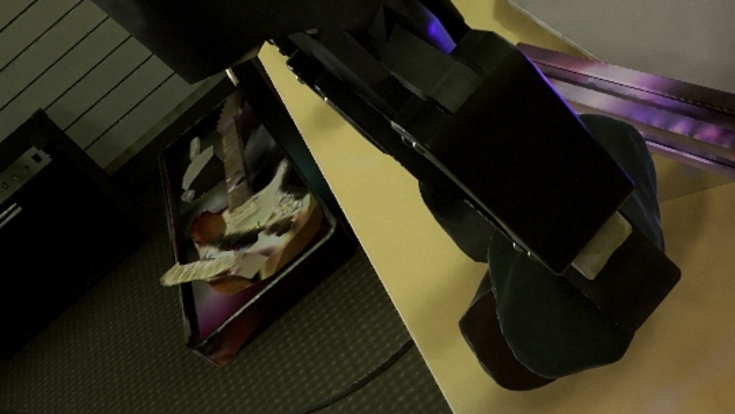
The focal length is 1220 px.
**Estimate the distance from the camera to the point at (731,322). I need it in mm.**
Approximately 433 millimetres

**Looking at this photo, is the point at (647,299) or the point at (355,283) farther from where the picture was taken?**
The point at (355,283)

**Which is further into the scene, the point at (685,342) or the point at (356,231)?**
The point at (356,231)

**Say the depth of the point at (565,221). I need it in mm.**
Approximately 264 millimetres

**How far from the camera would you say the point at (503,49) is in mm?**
Approximately 237 millimetres

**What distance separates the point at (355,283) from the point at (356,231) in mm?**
Approximately 1634 millimetres

